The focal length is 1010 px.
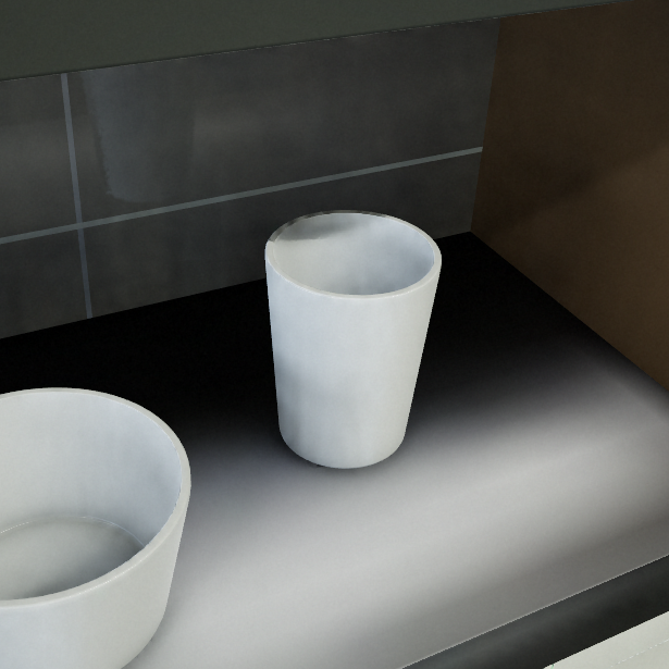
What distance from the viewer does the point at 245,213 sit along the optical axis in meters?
0.633

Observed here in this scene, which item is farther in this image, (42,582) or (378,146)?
(378,146)

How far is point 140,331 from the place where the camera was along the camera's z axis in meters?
0.610

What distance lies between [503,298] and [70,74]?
30.2 cm

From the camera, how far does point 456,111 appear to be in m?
0.669

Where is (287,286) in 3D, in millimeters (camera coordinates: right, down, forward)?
(-21, -22, 458)

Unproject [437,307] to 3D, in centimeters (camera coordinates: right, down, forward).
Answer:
(6.6, -1.7, 64.8)

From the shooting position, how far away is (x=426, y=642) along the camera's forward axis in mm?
433

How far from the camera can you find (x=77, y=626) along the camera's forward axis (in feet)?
1.210

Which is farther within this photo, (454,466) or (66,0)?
(454,466)

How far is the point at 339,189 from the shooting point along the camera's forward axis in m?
0.658

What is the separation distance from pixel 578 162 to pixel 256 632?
1.130 feet

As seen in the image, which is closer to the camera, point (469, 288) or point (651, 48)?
point (651, 48)

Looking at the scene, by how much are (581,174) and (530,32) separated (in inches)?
3.73

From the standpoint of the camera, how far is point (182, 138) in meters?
0.584

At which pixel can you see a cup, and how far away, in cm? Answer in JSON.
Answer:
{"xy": [337, 366], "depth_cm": 47.2}

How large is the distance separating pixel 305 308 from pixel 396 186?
24.4 centimetres

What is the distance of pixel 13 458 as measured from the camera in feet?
1.491
